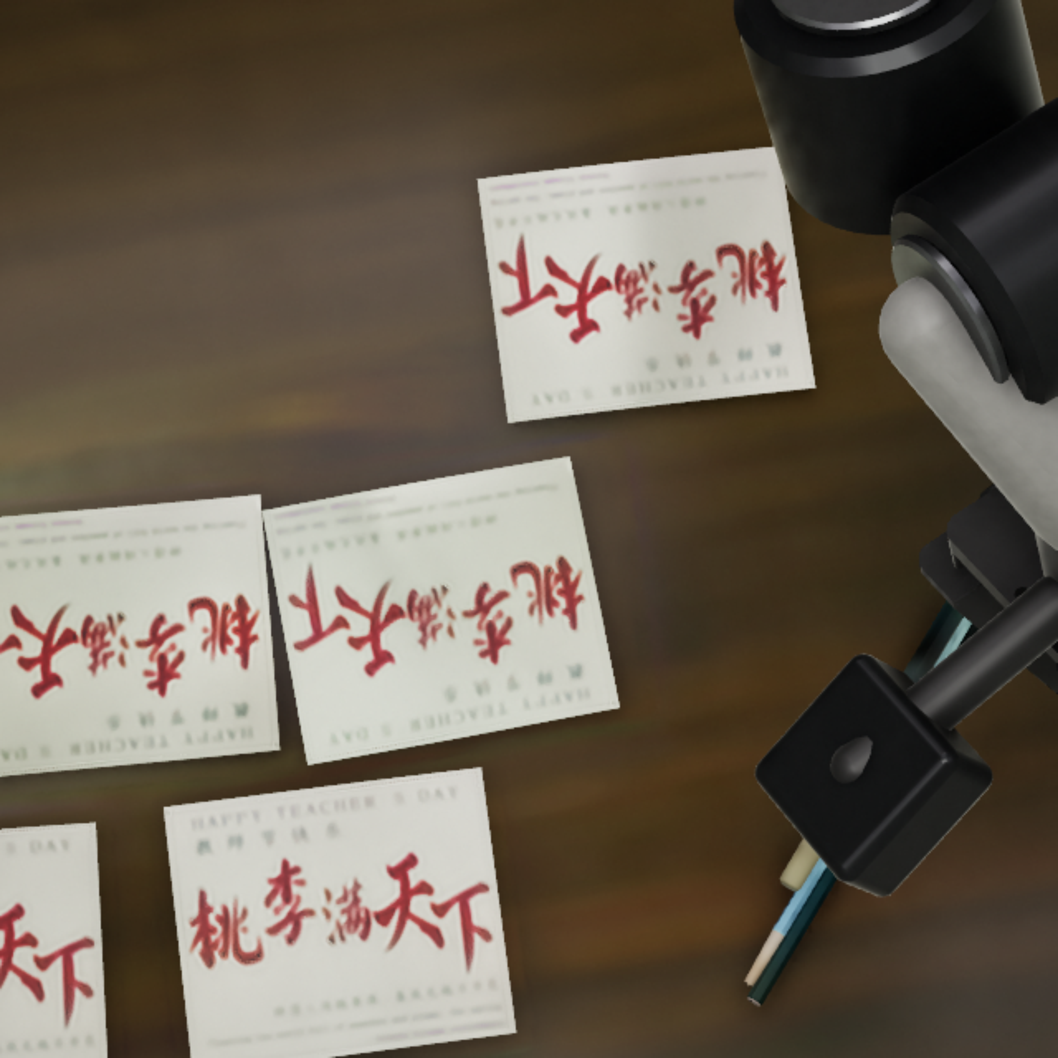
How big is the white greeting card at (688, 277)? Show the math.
True size ≈ 10.7 cm
Edges: (492, 300), (796, 265)
Size in pixels = √((796 - 492)² + (300 - 265)²) = 306 px
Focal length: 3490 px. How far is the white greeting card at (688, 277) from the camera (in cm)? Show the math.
Distance from the camera = focal length · true size / size in pixels = 3490 · 10.7 / 306 = 122.0 cm
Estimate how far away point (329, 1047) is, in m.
1.155
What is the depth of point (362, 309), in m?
1.221
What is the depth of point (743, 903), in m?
1.172
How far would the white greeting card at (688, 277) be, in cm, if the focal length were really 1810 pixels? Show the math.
Distance from the camera = focal length · true size / size in pixels = 1810 · 10.7 / 306 = 63.3 cm
